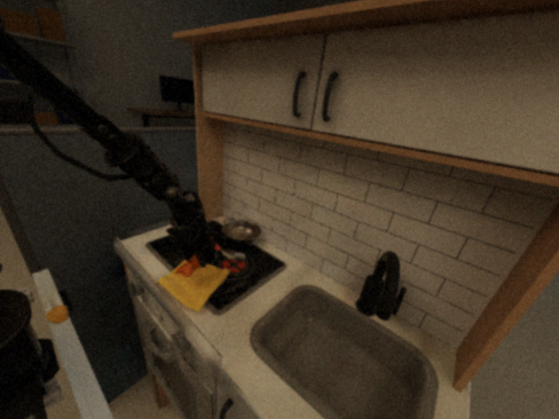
Euclidean the cupboard door at (281, 94)–pixel (387, 92):
16.9cm
camera depth of the cupboard door at (281, 94):
38.0cm
nearest to cam (the pot at (234, 228)|the orange toy at (190, 266)):
the orange toy
spatial distance the pot at (234, 228) to the orange toy at (190, 266):
21.0cm
the oven door at (190, 393) distance to camera:
44.3cm
camera-to-pixel (473, 95) distance:
23.9cm
